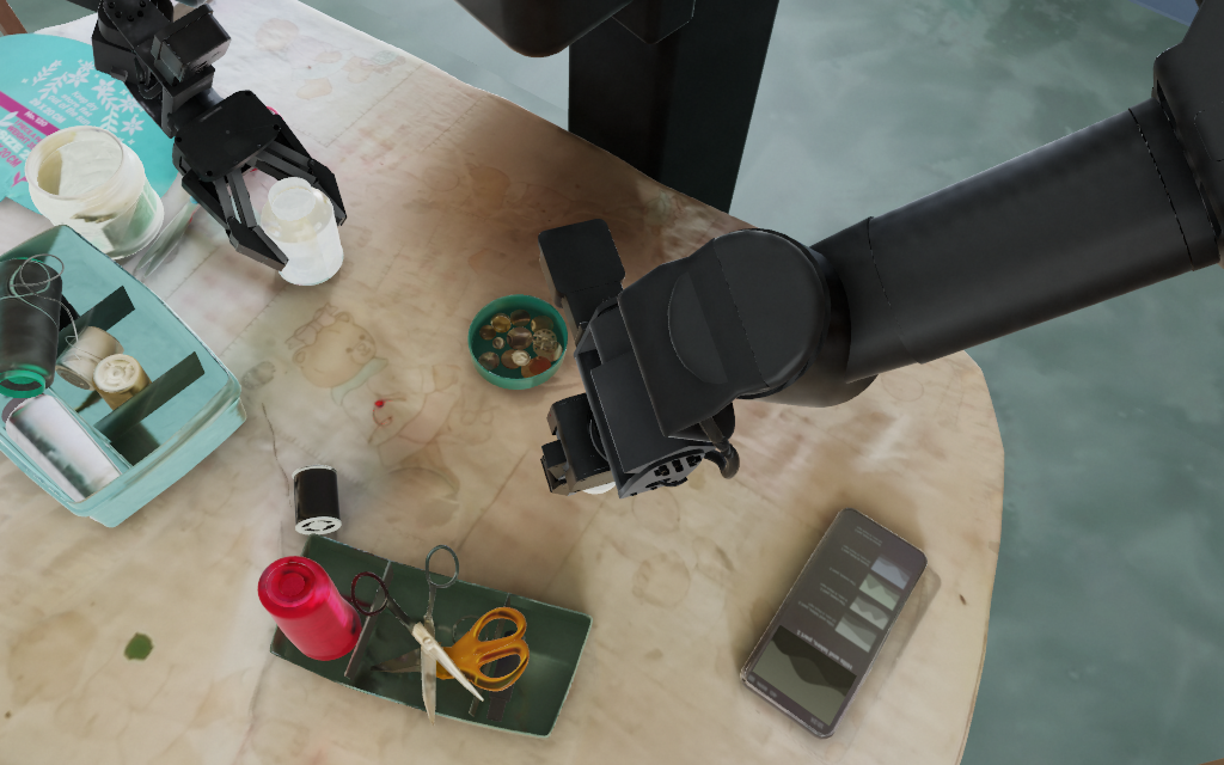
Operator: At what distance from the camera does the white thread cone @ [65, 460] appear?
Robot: Roughly 75.3cm
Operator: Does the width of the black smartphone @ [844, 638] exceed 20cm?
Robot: No
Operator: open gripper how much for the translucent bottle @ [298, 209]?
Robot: Roughly 5.5cm
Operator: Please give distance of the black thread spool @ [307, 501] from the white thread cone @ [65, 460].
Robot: Roughly 18.3cm
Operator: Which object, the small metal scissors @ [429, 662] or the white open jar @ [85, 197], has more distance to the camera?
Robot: The white open jar
